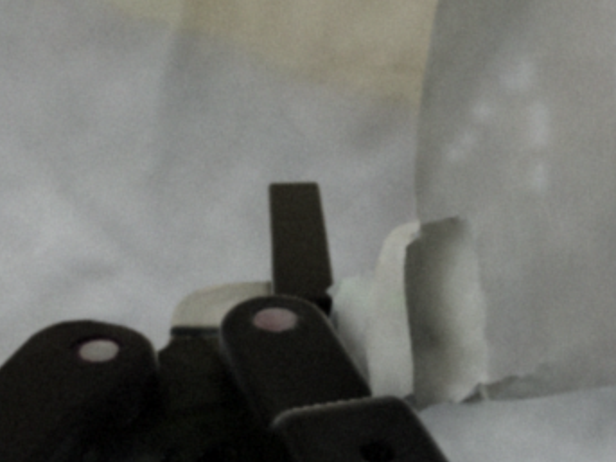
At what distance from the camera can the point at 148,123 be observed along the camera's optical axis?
24.5cm

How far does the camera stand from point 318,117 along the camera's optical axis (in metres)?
0.25

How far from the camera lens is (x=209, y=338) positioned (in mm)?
130

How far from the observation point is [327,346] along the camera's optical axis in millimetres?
118

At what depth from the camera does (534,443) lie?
12.0cm

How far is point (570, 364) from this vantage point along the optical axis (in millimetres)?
114

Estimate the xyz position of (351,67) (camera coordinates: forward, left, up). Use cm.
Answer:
(24.2, -0.8, 3.4)

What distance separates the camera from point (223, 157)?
0.25m

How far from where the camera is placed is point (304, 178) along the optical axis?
10.13 inches

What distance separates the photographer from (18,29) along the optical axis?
0.22m
